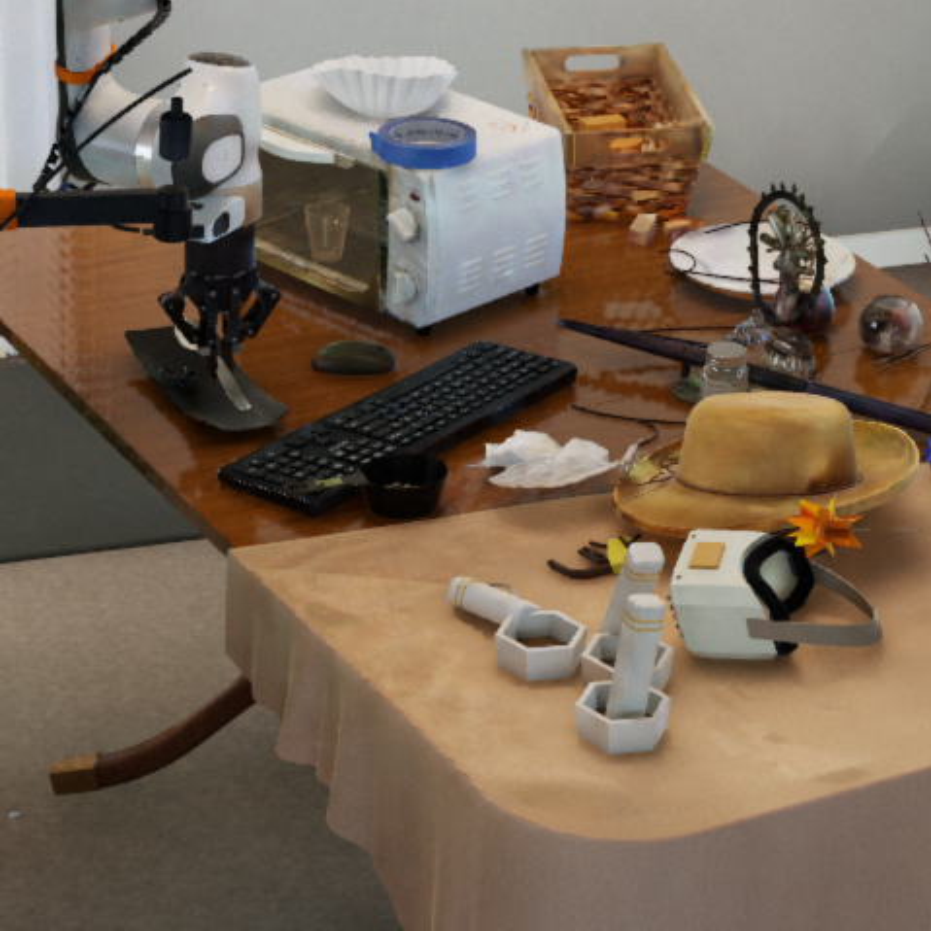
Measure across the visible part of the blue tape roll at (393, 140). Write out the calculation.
Real size ≈ 11.8 cm
Opposite edges: (371, 142), (476, 142)
Size in pixels = 476 − 371 = 105 px
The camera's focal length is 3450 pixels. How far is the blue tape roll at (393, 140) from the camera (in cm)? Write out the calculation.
Distance from the camera = focal length × real size ÷ size in pixels = 3450 × 11.8 ÷ 105 = 387.7 cm
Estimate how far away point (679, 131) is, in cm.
418.9
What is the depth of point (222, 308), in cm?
367.2
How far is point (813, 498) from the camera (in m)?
3.40
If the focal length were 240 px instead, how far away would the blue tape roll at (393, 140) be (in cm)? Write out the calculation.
Distance from the camera = focal length × real size ÷ size in pixels = 240 × 11.8 ÷ 105 = 27.0 cm
